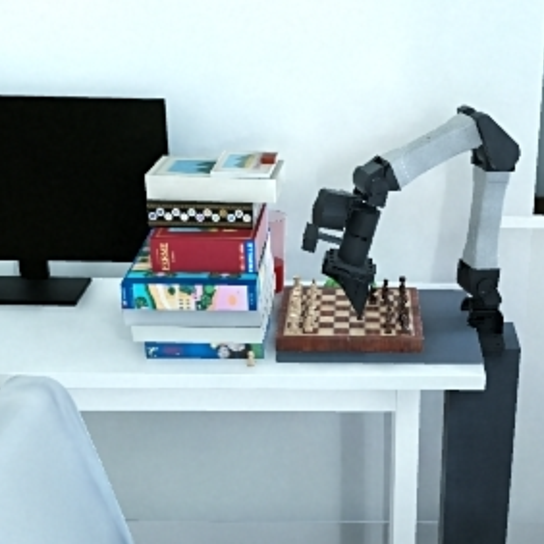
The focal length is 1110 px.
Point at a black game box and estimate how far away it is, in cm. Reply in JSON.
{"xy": [238, 217], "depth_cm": 206.1}
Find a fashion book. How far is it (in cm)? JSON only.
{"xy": [184, 334], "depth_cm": 206.5}
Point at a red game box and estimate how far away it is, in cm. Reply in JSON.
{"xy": [230, 244], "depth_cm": 201.7}
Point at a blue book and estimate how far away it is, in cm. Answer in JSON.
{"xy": [151, 350], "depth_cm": 207.6}
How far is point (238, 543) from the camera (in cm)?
279.2
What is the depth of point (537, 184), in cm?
245.0
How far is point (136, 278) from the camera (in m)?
2.005
